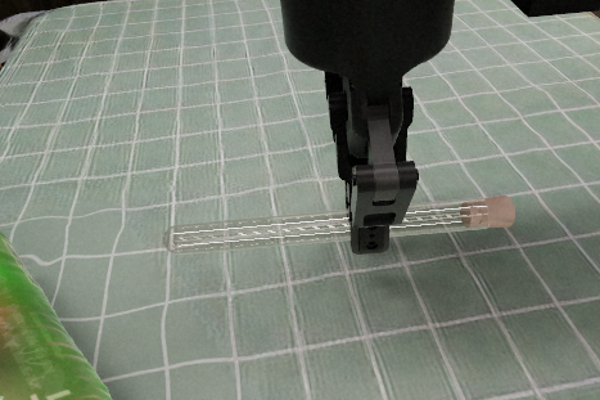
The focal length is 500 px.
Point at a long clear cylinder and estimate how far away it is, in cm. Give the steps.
Location: (211, 241)
Endpoints: (255, 217), (258, 248)
Size in pixels = sqrt((258 - 255)**2 + (248 - 217)**2) = 31 px
True size ~ 1.9 cm
Distance from the camera = focal length * true size / size in pixels = 500 * 1.9 / 31 = 30.6 cm
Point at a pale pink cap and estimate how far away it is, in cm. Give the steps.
Location: (499, 203)
Endpoints: (498, 195), (503, 227)
Size in pixels = sqrt((503 - 498)**2 + (227 - 195)**2) = 32 px
True size ~ 1.9 cm
Distance from the camera = focal length * true size / size in pixels = 500 * 1.9 / 32 = 29.7 cm
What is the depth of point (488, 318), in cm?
28.9
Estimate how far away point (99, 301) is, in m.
0.314
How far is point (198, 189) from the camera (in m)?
0.394
